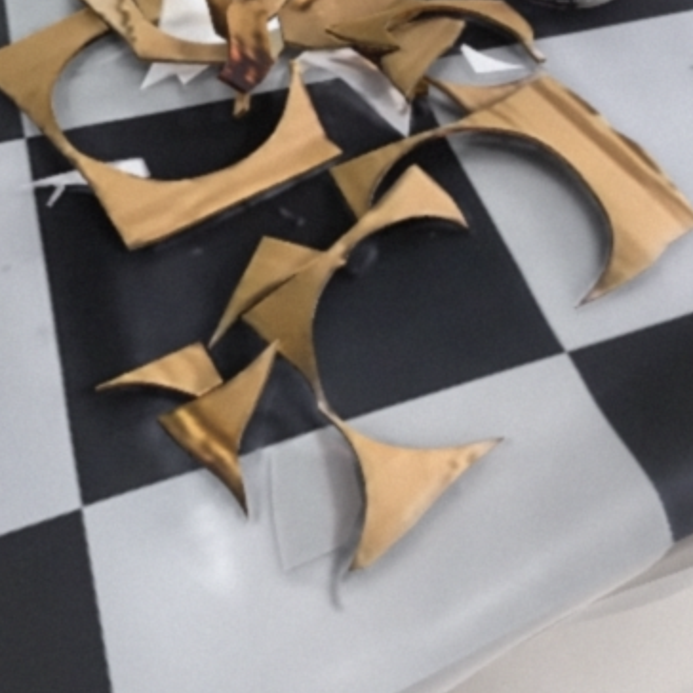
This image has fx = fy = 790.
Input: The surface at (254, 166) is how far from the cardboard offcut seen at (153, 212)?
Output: 1.4 inches or so.
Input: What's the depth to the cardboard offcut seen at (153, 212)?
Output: 9.6 inches or so.
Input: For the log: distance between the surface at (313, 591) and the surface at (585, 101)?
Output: roughly 7.6 inches
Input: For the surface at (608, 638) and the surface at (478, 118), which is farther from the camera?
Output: The surface at (608, 638) is further away.
